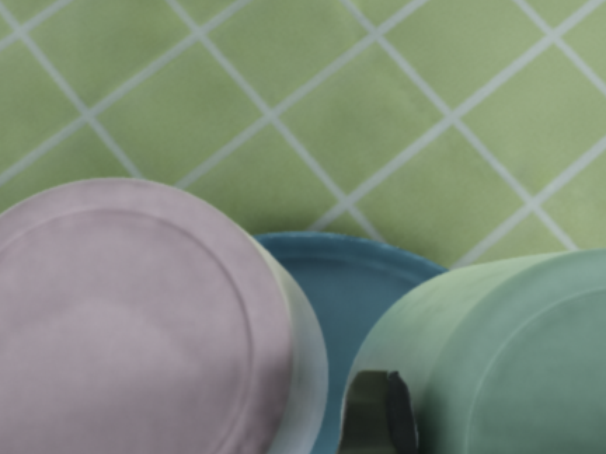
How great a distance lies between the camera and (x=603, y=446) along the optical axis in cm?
10.8

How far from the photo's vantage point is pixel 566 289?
0.365 ft

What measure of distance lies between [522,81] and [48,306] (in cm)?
20.3

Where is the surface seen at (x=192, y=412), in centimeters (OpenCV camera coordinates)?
(-1.6, 2.7, 12.3)

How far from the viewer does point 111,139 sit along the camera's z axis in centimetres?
27.7

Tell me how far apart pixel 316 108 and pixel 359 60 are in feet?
0.07

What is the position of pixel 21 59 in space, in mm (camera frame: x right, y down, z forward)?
(-96, -57, 283)

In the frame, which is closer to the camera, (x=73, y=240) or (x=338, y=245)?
(x=73, y=240)

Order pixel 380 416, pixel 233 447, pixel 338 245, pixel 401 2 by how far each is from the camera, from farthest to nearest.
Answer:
pixel 401 2, pixel 338 245, pixel 233 447, pixel 380 416

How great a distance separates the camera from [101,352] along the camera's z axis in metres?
0.12

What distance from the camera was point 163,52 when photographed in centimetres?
28.4

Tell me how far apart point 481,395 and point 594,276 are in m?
0.02

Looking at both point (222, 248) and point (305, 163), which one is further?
point (305, 163)

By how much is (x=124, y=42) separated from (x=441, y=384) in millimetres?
209

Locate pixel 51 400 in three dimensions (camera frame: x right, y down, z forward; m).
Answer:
(-0.037, 0.026, 0.123)

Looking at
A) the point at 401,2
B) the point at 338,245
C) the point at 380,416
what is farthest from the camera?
the point at 401,2

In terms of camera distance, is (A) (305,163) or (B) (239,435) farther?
(A) (305,163)

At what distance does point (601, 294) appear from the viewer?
0.11 metres

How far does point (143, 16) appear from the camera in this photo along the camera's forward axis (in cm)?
28.7

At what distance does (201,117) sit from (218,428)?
17.1 centimetres

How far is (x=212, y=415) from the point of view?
123mm

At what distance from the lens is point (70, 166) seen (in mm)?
275

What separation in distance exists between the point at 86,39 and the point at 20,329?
0.18 metres
